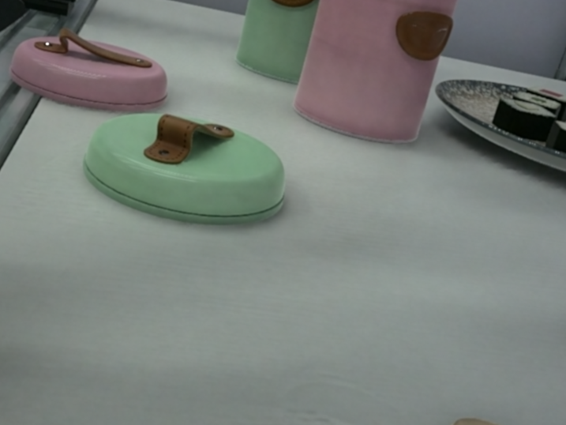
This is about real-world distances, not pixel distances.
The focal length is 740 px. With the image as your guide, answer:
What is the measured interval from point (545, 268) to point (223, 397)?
0.786 ft

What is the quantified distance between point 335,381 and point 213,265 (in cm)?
8.6

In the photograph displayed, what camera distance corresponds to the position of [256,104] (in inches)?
23.43

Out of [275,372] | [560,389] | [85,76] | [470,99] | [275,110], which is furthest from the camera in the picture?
[470,99]

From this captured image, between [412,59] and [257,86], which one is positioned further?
[257,86]

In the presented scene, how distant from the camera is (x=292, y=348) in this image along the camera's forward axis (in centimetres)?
28.3

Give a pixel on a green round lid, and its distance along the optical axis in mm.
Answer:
(200, 187), 360 mm

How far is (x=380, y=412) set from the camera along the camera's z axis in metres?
0.259

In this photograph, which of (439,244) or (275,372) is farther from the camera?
(439,244)

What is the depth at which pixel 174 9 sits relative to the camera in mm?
920

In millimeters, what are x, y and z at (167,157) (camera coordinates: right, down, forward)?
(-58, -28, 372)

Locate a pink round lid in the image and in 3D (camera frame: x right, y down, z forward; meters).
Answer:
(58, 60), at (-0.152, -0.103, 0.496)

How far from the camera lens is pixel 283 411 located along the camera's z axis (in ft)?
0.812

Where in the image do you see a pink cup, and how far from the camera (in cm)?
[405, 19], 53.3 cm

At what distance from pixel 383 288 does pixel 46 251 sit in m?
0.152

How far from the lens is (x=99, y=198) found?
36.5cm

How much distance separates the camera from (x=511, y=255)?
421 mm

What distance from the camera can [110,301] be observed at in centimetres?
28.3

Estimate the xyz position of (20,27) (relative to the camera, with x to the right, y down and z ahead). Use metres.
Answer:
(-0.246, -0.174, 0.688)

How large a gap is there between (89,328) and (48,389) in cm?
3.7
